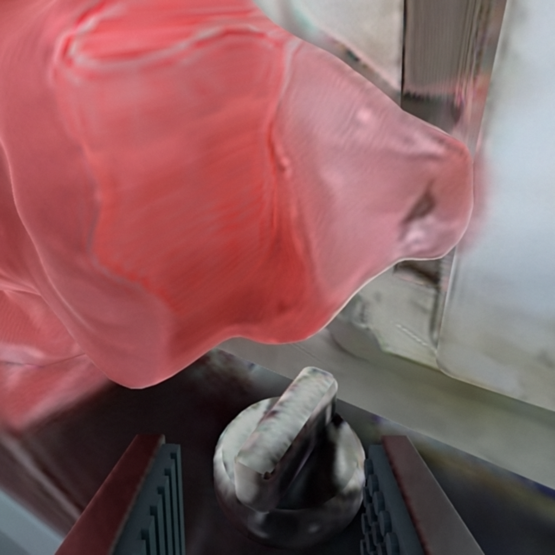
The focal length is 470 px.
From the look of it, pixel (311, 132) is 12.2 centimetres from the camera.
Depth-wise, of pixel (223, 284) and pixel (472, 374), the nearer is pixel (223, 284).
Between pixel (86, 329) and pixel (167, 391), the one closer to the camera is pixel (86, 329).
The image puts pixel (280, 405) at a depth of 12.3 centimetres.
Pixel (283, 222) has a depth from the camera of 12.9 centimetres.
